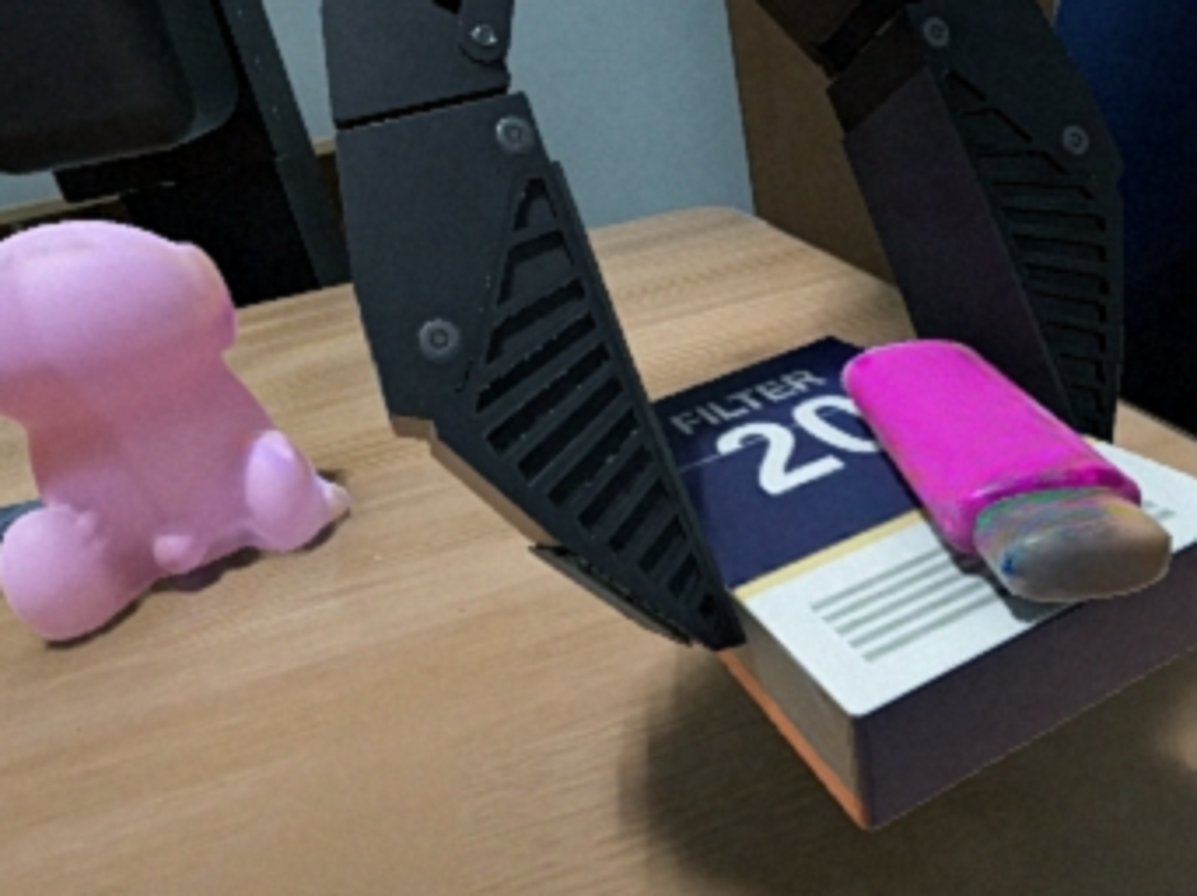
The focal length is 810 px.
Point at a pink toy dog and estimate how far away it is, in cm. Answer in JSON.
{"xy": [145, 502], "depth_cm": 25.0}
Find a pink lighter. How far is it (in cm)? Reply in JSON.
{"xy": [1037, 474], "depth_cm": 8.8}
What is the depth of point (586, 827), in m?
0.149
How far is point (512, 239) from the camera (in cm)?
9.9
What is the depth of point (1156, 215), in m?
0.436
